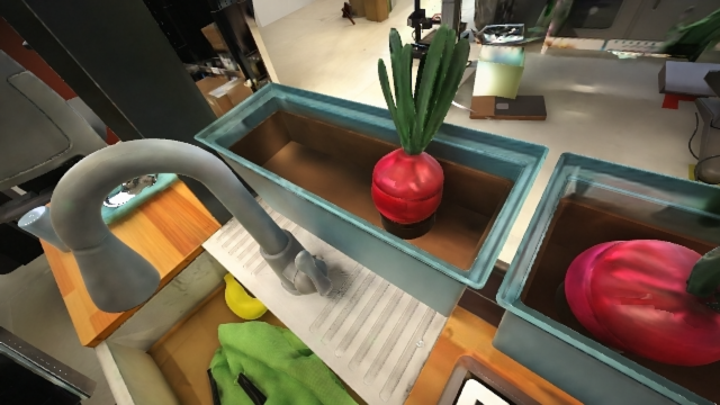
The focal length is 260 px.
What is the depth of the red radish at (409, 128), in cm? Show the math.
True size: about 10.0 cm
Edge pixels: (392, 220), (424, 54)
Apparent size = sqrt((424 - 392)^2 + (220 - 54)^2) = 169 px
Distance = focal length * true size / apparent size = 260 * 10.0 / 169 = 15.4 cm
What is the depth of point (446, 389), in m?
0.220
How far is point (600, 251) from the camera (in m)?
0.119
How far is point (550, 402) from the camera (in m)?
0.205
